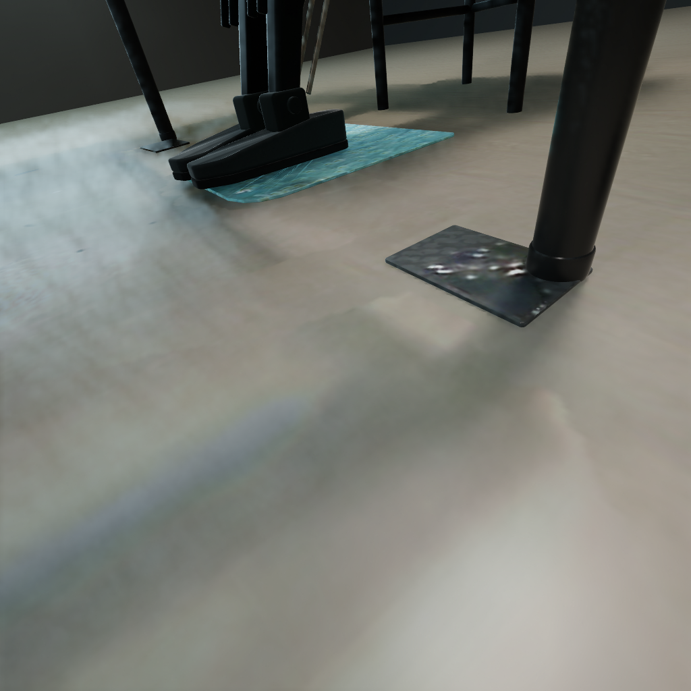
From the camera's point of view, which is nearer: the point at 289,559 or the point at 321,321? Closer: the point at 289,559
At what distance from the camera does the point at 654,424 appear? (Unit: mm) Around 176 mm.
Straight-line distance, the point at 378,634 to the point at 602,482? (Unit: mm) 109 mm or so.
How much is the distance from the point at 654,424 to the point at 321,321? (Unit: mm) About 198 mm apart.
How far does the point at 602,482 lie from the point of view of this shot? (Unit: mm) Maybe 159 mm.
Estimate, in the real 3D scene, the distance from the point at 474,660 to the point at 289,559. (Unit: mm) Around 72 mm, point to point.
